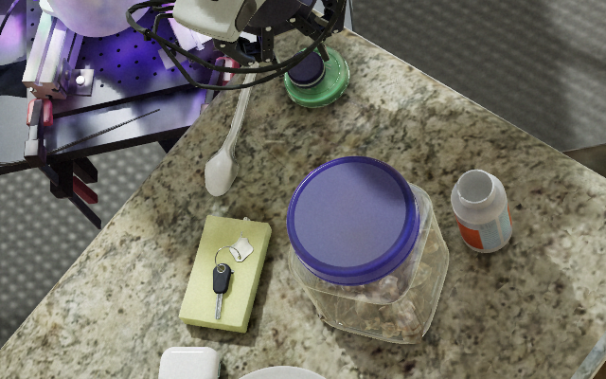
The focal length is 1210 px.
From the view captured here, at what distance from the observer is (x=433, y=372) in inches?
45.10

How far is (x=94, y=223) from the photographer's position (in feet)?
5.84

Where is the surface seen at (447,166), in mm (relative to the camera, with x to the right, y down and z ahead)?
(147, -24, 1232)

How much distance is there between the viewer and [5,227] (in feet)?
8.17

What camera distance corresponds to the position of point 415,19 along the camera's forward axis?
8.094 feet

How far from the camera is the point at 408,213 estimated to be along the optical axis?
102.8 cm

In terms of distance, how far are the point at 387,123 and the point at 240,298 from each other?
0.794 feet

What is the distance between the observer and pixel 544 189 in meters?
1.20

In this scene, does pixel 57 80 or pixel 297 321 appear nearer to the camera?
pixel 297 321

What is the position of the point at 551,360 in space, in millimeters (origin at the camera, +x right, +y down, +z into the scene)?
(230, 158, 1124)

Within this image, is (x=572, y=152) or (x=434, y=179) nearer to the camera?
(x=434, y=179)

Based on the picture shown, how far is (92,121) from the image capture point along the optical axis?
164.1cm

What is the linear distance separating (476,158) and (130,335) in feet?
1.30

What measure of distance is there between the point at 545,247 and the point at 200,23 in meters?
0.40

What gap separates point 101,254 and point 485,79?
126.0cm

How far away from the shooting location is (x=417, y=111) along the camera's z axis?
1.27m

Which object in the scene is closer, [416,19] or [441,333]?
[441,333]
